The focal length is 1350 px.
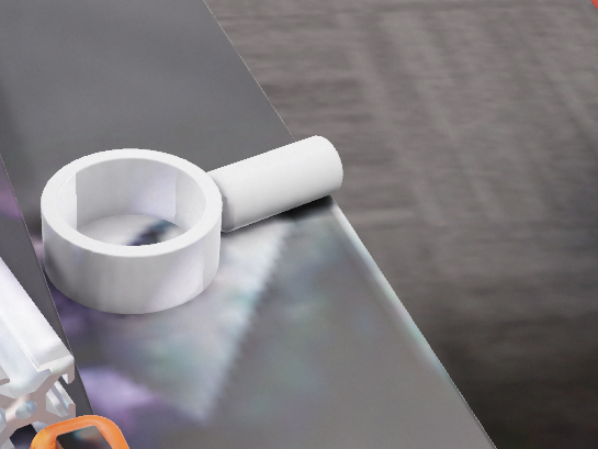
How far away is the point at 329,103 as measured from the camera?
84.91 inches

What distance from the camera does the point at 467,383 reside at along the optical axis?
1671 millimetres

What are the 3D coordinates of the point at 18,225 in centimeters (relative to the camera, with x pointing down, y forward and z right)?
(0.1, 62.3, -13.0)

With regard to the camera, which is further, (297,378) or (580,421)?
(580,421)

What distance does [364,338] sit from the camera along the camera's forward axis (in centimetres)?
63.4

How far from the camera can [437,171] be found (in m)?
2.030

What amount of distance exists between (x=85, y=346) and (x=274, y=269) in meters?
0.107

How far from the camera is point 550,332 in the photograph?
1.761 m

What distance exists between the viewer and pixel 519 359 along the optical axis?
1714 millimetres

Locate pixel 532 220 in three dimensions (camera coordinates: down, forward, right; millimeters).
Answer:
(-6, 1953, 339)

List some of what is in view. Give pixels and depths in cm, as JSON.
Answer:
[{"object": "white cylinder", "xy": [288, 171], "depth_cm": 68.7}]

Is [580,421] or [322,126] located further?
[322,126]

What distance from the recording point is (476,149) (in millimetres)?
2086

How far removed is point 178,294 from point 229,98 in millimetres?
188

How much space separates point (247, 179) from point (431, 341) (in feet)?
3.553

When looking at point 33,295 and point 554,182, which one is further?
point 554,182

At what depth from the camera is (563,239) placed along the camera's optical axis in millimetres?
1921

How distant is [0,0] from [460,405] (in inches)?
16.89
